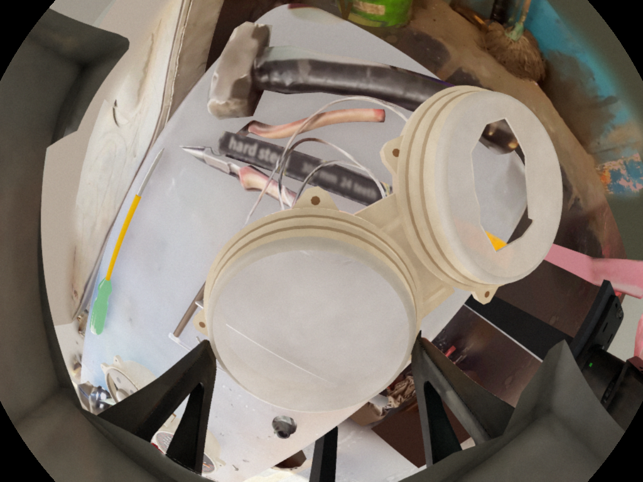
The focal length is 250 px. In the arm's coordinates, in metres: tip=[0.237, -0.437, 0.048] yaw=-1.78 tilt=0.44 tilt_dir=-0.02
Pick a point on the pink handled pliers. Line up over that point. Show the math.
Pink handled pliers: at (254, 180)
Spot straight below the gripper: (328, 288)
Offset right in the picture ≈ -0.061 m
Offset up in the picture ≈ 0.092 m
Picture right, in the arm's axes = (cos(yaw), sin(yaw)) = (cos(-1.78), sin(-1.78)) = (-0.208, -0.978)
Picture up, in the arm's axes = (-sin(yaw), cos(yaw)) = (0.978, -0.208)
Move = offset right × picture right + offset up × picture up = -0.061 × (-0.208, -0.978) + 0.092 × (0.978, -0.208) = (0.103, 0.041) m
Target = tip + move = (0.237, -0.437) + (0.103, 0.041) = (0.340, -0.396) m
Length of the move = √(0.103² + 0.041²) = 0.111 m
Lined up already (within 0.02 m)? 0.111 ≥ 0.02, so no
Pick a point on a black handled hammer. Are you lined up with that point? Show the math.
Black handled hammer: at (319, 73)
Spot straight below the gripper: (328, 288)
Offset right in the picture ≈ -0.004 m
Offset up in the picture ≈ 0.173 m
Picture right, in the arm's axes = (cos(yaw), sin(yaw)) = (cos(-1.78), sin(-1.78)) = (-0.208, -0.978)
Picture up, in the arm's axes = (-sin(yaw), cos(yaw)) = (0.978, -0.208)
Move = offset right × picture right + offset up × picture up = -0.004 × (-0.208, -0.978) + 0.173 × (0.978, -0.208) = (0.170, -0.032) m
Target = tip + move = (0.237, -0.437) + (0.170, -0.032) = (0.407, -0.469) m
Length of the move = √(0.170² + (-0.032)²) = 0.173 m
Lined up (within 0.02 m)? 0.173 ≥ 0.02, so no
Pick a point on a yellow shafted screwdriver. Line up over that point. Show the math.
Yellow shafted screwdriver: at (101, 314)
Spot straight below the gripper: (328, 288)
Offset right in the picture ≈ -0.291 m
Offset up in the picture ≈ -0.056 m
Picture right, in the arm's axes = (cos(yaw), sin(yaw)) = (cos(-1.78), sin(-1.78)) = (-0.208, -0.978)
Picture up, in the arm's axes = (-sin(yaw), cos(yaw)) = (0.978, -0.208)
Move = offset right × picture right + offset up × picture up = -0.291 × (-0.208, -0.978) + (-0.056) × (0.978, -0.208) = (0.006, 0.296) m
Target = tip + move = (0.237, -0.437) + (0.006, 0.296) = (0.243, -0.141) m
Length of the move = √(0.006² + 0.296²) = 0.296 m
Lined up already (within 0.02 m)? 0.296 ≥ 0.02, so no
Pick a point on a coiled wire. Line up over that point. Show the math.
Coiled wire: at (335, 161)
Spot straight below the gripper: (328, 288)
Offset right in the picture ≈ 0.007 m
Offset up in the picture ≈ 0.104 m
Picture right, in the arm's axes = (cos(yaw), sin(yaw)) = (cos(-1.78), sin(-1.78)) = (-0.208, -0.978)
Picture up, in the arm's axes = (-sin(yaw), cos(yaw)) = (0.978, -0.208)
Move = offset right × picture right + offset up × picture up = 0.007 × (-0.208, -0.978) + 0.104 × (0.978, -0.208) = (0.100, -0.028) m
Target = tip + move = (0.237, -0.437) + (0.100, -0.028) = (0.337, -0.465) m
Length of the move = √(0.100² + (-0.028)²) = 0.104 m
Lined up already (within 0.02 m)? 0.104 ≥ 0.02, so no
